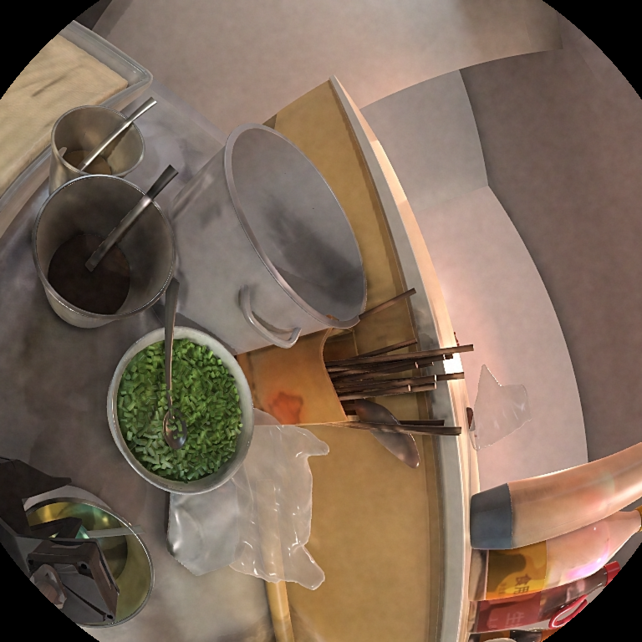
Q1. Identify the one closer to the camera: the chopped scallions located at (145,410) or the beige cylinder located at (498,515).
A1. chopped scallions

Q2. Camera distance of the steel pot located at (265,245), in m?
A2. 0.504

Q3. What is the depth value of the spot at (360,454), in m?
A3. 0.329

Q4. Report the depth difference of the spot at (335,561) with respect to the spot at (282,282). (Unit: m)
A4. 0.061

